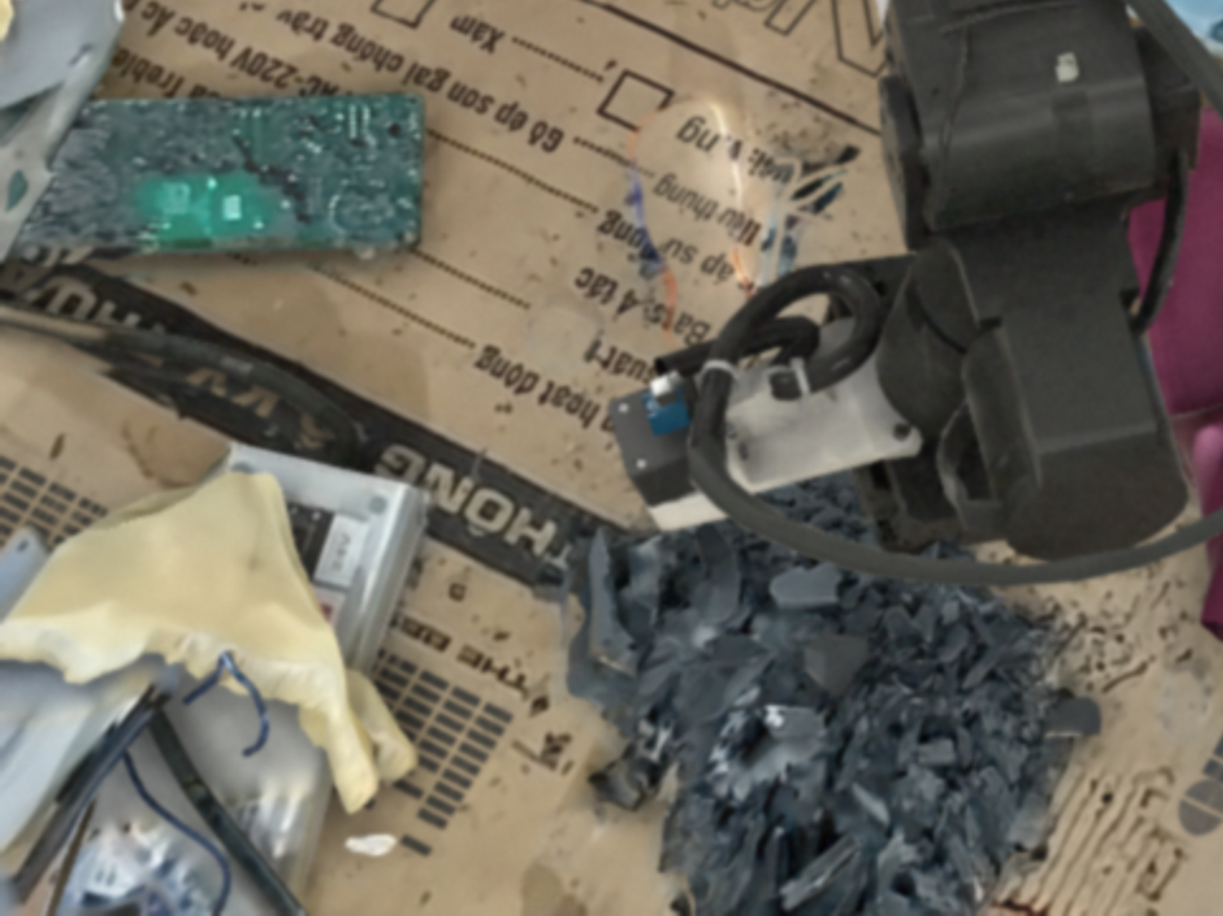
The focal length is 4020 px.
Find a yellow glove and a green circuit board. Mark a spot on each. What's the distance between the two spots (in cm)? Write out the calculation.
Yellow glove: pixel (227, 539), depth ≈ 140.4 cm
Green circuit board: pixel (282, 171), depth ≈ 153.2 cm
Difference in the image plane ≈ 13.6 cm
Depth difference = 153.2 - 140.4 = 12.8 cm
Distance = √(difference in the image plane² + depth difference²) = √(13.6² + 12.8²) = 18.7 cm
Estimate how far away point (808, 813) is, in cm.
140.0
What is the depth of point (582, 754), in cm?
143.5
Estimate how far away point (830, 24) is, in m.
1.568
